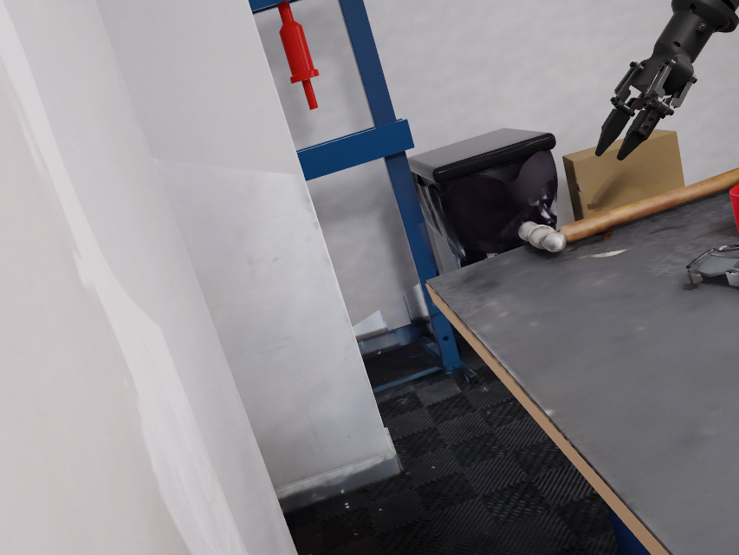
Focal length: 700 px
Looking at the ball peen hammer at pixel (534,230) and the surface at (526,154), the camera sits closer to the ball peen hammer at pixel (534,230).
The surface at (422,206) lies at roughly 2.83 metres from the camera.
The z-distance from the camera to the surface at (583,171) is 2.63 metres.
